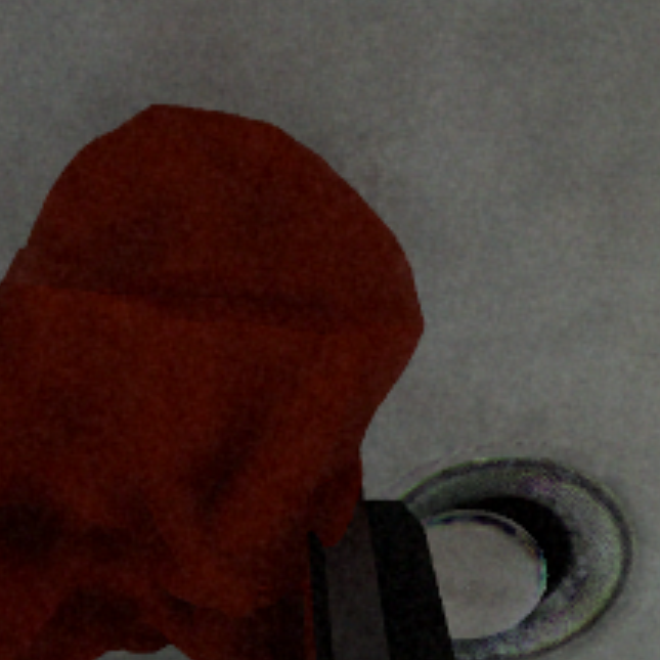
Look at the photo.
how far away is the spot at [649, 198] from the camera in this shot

The camera's distance to the spot at [649, 198] comes out to 16.5cm.

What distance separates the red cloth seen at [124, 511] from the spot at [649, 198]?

The actual distance between the red cloth seen at [124, 511] and the spot at [649, 198] is close to 12.3cm.

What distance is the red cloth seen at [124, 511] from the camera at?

Relative to the camera, the red cloth seen at [124, 511] sits at a depth of 8.4cm.

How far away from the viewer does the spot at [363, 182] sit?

Relative to the camera, the spot at [363, 182] sits at a depth of 16.2cm.

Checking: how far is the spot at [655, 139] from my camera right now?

The spot at [655, 139] is at a depth of 16.0cm.

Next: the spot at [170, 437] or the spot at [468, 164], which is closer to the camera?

Of the spot at [170, 437] and the spot at [468, 164], nearest the camera position is the spot at [170, 437].

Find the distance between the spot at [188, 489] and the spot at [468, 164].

The actual distance between the spot at [188, 489] and the spot at [468, 164] is close to 10.2cm.

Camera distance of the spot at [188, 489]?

From where the picture was taken, the spot at [188, 489] is about 7.8cm away.

